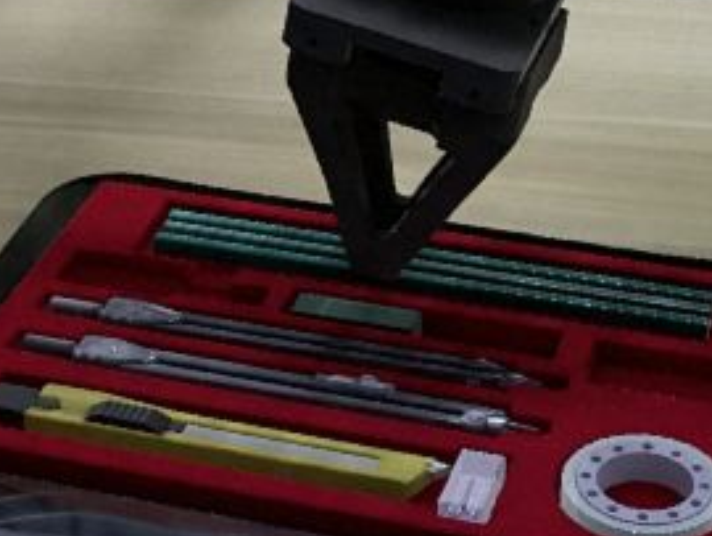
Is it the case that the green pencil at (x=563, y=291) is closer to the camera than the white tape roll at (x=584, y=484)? nope
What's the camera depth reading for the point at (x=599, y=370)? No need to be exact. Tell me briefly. Close to 26 inches.
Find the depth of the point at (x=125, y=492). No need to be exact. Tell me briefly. Around 24 inches.
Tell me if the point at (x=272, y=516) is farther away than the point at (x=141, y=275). nope
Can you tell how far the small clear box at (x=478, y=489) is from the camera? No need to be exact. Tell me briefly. Estimated at 24 inches.
